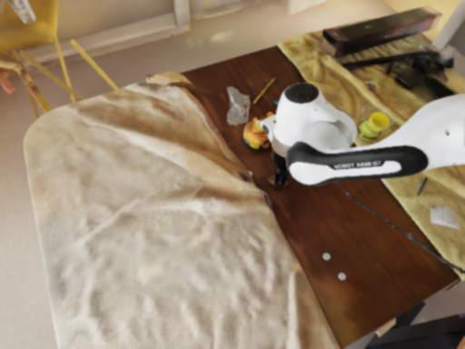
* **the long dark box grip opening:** 10.2 cm
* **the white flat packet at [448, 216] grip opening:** 7.2 cm
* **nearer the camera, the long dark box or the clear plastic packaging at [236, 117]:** the clear plastic packaging
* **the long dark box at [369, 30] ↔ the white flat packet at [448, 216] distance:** 76.3 cm
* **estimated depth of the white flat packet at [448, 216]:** 92.9 cm
